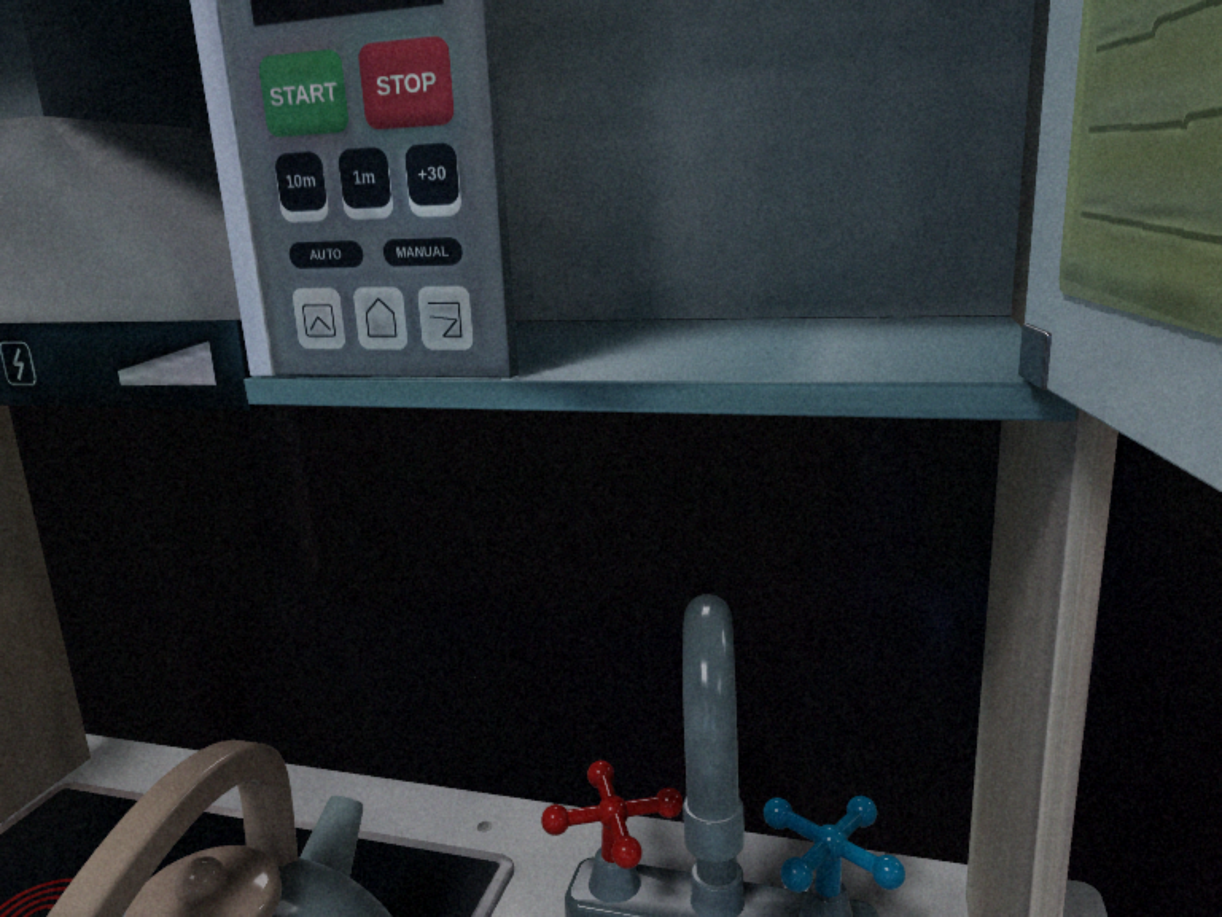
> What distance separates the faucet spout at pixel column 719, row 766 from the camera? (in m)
0.281 m
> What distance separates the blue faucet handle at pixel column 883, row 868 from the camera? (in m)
0.328 m
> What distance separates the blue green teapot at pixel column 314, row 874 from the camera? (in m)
0.318 m
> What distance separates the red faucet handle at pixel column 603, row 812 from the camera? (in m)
0.367 m
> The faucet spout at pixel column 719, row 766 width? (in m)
0.016 m
